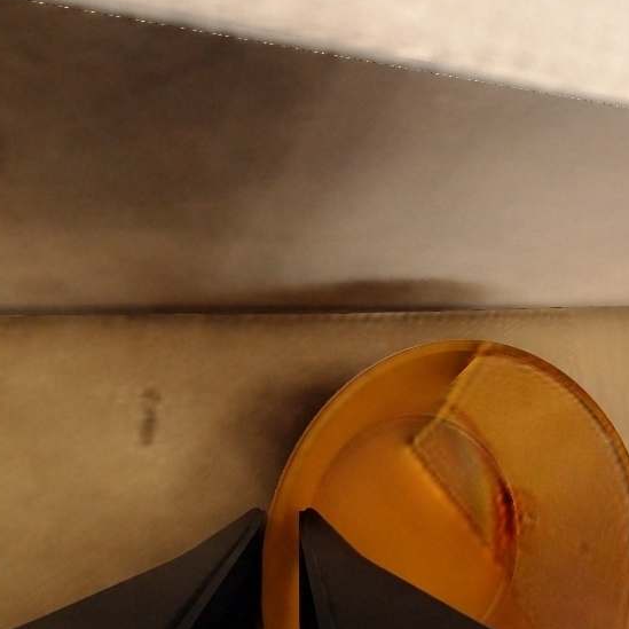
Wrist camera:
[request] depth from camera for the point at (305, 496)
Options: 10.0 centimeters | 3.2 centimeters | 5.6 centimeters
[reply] 10.0 centimeters
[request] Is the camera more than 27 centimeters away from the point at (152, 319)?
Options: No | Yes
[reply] No
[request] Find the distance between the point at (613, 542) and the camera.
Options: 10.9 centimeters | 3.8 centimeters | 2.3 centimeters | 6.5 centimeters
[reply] 10.9 centimeters
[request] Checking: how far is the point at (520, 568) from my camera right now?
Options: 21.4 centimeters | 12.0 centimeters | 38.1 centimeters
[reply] 12.0 centimeters
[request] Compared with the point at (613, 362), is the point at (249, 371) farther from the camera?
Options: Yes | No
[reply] No
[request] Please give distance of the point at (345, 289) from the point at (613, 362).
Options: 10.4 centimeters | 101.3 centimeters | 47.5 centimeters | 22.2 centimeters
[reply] 10.4 centimeters
